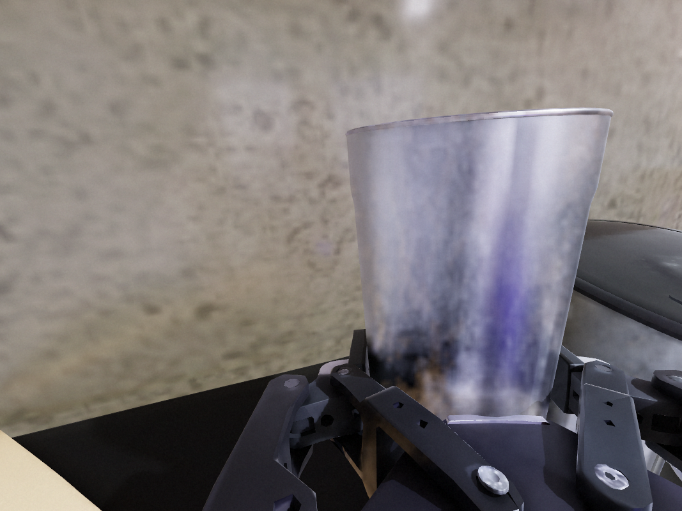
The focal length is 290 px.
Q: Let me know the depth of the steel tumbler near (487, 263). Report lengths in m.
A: 0.074 meters
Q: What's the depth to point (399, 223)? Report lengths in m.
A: 0.082 meters
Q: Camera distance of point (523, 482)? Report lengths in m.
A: 0.061 meters
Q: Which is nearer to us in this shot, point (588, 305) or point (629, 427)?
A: point (629, 427)
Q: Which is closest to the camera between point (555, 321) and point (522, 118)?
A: point (522, 118)
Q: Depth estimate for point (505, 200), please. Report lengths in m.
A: 0.067 meters
